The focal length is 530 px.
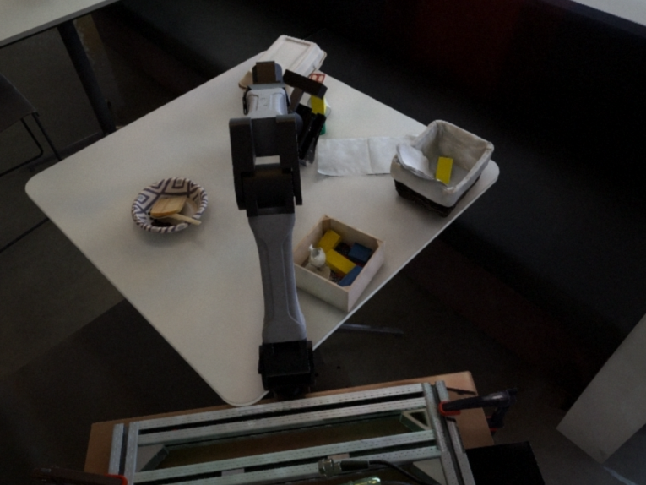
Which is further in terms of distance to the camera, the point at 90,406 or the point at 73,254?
the point at 73,254

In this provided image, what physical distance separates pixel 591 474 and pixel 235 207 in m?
1.183

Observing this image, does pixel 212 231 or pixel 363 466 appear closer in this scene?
pixel 363 466

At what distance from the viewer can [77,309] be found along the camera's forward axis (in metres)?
1.851

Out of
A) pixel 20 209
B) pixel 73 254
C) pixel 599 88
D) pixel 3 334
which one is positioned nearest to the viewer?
pixel 599 88

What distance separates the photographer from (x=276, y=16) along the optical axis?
7.110 feet

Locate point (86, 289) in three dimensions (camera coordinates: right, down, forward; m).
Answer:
(-0.843, 0.167, 1.906)

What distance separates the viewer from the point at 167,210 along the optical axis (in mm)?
1066

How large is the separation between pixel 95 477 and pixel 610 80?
4.785 ft

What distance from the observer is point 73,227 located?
1091mm

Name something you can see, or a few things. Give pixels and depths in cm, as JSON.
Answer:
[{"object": "yellow block", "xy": [325, 243], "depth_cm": 101.1}, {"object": "patterned paper bowl", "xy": [187, 191], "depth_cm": 112.3}, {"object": "light wooden scoop", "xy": [161, 209], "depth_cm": 107.7}, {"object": "lined basket", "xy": [466, 144], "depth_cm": 111.7}]

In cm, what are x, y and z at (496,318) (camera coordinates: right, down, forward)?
(52.8, 23.1, 163.0)

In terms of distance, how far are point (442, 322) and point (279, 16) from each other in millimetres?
1371

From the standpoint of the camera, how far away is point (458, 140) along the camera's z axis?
1.125 metres

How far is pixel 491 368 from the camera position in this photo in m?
1.643

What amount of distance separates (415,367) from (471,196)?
2.390 feet

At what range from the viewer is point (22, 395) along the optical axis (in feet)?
3.804

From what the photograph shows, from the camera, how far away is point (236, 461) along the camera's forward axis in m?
0.760
